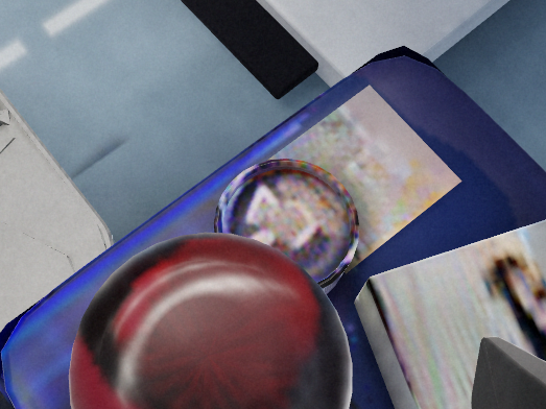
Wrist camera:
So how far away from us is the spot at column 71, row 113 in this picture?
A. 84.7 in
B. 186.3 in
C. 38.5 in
C.
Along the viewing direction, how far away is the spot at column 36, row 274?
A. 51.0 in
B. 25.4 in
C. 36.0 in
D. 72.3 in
B.
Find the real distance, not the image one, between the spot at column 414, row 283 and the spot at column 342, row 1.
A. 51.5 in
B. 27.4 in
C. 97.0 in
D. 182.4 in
B.
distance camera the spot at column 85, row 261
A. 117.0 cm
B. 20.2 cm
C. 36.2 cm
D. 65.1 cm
D.
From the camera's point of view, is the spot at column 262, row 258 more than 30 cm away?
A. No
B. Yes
A.
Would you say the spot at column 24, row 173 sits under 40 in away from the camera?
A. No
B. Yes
B.
